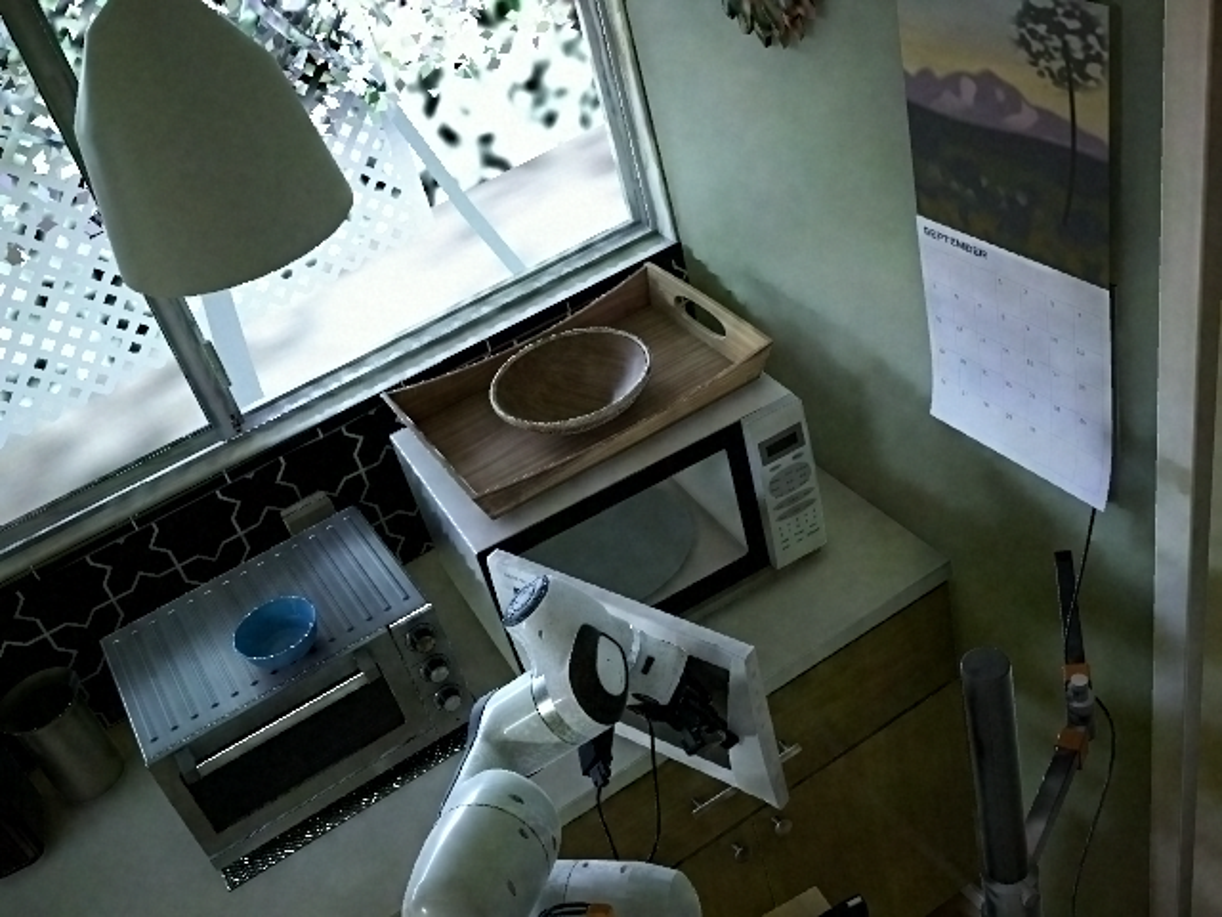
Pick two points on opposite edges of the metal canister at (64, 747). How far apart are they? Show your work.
Actual span ≈ 21.2 cm
Edge pixels: (25, 678), (93, 799)
Span in pixels = √((93 - 25)² + (799 - 678)²) = 139 px
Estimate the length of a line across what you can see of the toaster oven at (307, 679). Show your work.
Actual span ≈ 41.5 cm
Edge pixels: (151, 774), (431, 605)
Span in pixels = √((431 - 151)² + (774 - 605)²) = 327 px
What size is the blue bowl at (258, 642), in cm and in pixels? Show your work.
Actual span ≈ 11.8 cm
Edge pixels: (249, 660), (309, 600)
Span in pixels = √((309 - 249)² + (660 - 600)²) = 85 px
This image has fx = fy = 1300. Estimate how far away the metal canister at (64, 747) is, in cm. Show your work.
Distance from the camera = focal length · actual span / span in pixels = 1300 · 21.2 / 139 = 198.3 cm
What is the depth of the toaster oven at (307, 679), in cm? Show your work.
Distance from the camera = focal length · actual span / span in pixels = 1300 · 41.5 / 327 = 165.0 cm
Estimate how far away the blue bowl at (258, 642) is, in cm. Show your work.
Distance from the camera = focal length · actual span / span in pixels = 1300 · 11.8 / 85 = 180.5 cm
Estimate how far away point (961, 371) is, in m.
1.678
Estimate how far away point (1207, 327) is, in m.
1.286
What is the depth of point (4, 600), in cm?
194.0
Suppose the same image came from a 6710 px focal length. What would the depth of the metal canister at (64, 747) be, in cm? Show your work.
Distance from the camera = focal length · actual span / span in pixels = 6710 · 21.2 / 139 = 1023.4 cm
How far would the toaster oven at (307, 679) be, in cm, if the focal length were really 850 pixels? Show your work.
Distance from the camera = focal length · actual span / span in pixels = 850 · 41.5 / 327 = 107.9 cm
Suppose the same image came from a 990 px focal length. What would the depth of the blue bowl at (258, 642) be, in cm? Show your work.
Distance from the camera = focal length · actual span / span in pixels = 990 · 11.8 / 85 = 137.4 cm
